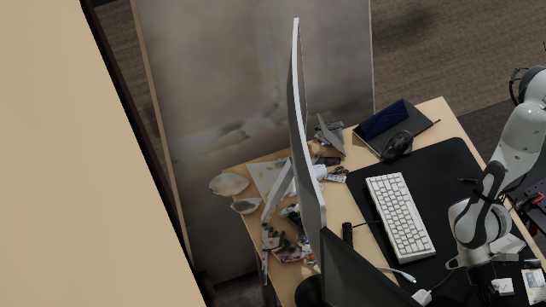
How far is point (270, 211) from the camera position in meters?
4.144

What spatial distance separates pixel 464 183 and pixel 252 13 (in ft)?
2.740

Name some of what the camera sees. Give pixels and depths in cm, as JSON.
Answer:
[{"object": "pale flat disc", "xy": [226, 185], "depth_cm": 432.6}, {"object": "small whitish round container", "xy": [248, 206], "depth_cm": 422.2}, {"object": "white keyboard", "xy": [401, 217], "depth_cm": 414.8}, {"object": "dark blue glasses case", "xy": [381, 124], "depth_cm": 438.7}, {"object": "black mouse", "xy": [403, 143], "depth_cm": 431.6}, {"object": "monitor", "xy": [313, 207], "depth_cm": 371.5}]

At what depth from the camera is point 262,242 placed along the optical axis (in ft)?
13.678

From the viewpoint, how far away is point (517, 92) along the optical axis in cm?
549.0

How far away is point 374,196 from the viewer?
420.5 centimetres

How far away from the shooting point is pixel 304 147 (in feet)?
12.263

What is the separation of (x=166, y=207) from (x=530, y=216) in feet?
5.042

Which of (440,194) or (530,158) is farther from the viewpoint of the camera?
(440,194)

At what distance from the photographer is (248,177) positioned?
14.261ft

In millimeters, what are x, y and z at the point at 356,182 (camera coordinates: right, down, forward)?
(257, 91, 4291)

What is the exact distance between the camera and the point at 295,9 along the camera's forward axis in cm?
417.0

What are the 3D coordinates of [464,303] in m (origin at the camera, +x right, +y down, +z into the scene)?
(0.548, 0.428, 3.970)

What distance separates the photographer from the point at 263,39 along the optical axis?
421.2cm

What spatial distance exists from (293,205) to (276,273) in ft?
0.794

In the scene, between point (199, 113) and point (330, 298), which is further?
point (199, 113)

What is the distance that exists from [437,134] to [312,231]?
749 millimetres

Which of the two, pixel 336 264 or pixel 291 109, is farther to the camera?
pixel 291 109
